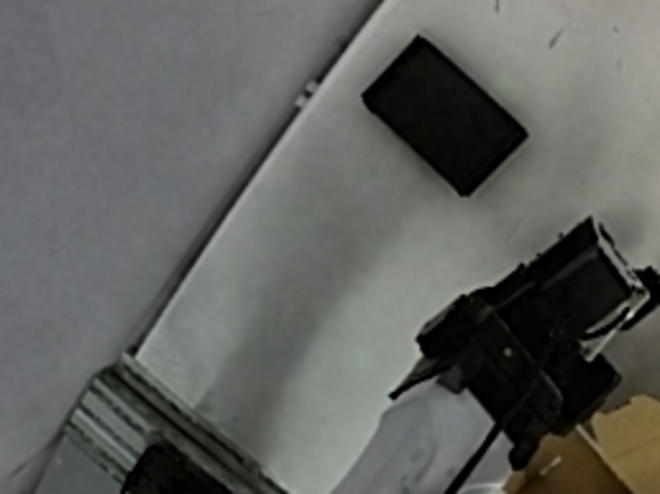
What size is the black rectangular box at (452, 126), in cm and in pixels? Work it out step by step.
True size ≈ 13.2 cm
Endpoints: (390, 64), (496, 170)
Size in pixels = √((496 − 390)² + (170 − 64)²) = 150 px
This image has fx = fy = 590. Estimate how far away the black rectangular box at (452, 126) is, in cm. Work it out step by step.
Distance from the camera = focal length × true size ÷ size in pixels = 590 × 13.2 ÷ 150 = 51.9 cm
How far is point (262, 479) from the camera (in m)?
0.62
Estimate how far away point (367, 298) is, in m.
0.55
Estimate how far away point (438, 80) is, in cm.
48.6
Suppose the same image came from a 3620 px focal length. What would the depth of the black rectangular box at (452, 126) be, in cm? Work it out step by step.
Distance from the camera = focal length × true size ÷ size in pixels = 3620 × 13.2 ÷ 150 = 318.6 cm
